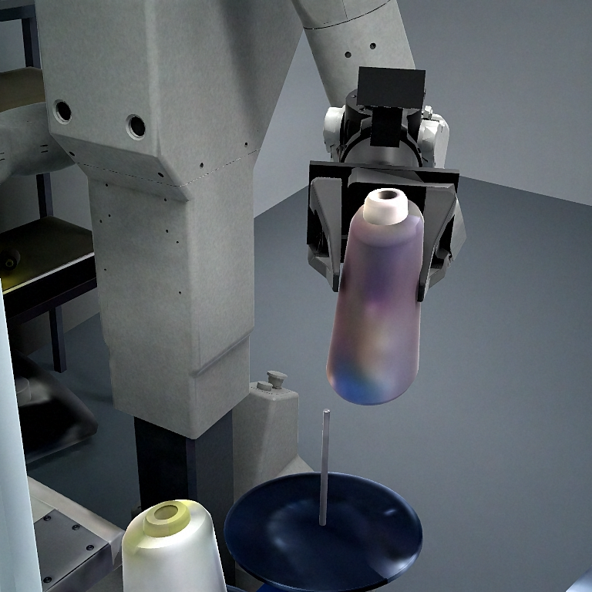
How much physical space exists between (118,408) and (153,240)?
325 millimetres

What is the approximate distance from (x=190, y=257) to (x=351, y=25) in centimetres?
37.7

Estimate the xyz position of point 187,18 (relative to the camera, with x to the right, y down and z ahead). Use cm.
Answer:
(-12.9, -32.9, 105.0)

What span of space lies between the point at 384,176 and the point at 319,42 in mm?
484

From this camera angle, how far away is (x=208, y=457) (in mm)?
1425

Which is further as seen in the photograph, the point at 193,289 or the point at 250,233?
the point at 250,233

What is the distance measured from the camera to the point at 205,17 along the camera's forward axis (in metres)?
1.079

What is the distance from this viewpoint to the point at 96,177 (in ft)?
3.988

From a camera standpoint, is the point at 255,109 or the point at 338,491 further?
the point at 255,109

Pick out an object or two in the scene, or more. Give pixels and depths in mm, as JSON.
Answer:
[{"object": "thread stand", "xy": [348, 529], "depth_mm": 623}]

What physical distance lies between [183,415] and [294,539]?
730 mm

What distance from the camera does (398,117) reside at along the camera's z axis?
0.594 meters

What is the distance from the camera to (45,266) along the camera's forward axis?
91.18 inches

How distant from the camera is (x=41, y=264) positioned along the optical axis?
2.327 m

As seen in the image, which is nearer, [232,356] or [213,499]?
[232,356]

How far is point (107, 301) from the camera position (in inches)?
51.56

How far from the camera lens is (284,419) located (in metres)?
1.675

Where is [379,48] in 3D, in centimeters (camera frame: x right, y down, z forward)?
(9.6, -28.6, 101.8)
